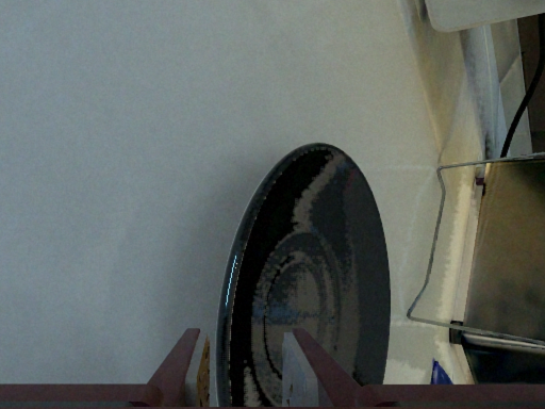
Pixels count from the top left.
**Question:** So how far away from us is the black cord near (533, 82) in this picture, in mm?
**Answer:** 709 millimeters.

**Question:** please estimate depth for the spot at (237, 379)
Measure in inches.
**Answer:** 6.8 inches.

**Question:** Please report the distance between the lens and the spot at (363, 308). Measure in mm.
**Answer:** 269 millimeters.

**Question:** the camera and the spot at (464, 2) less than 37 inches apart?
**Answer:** Yep.

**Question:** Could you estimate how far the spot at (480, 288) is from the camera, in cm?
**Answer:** 52.7 centimeters.

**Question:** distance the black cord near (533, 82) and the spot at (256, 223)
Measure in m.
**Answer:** 0.668 meters.

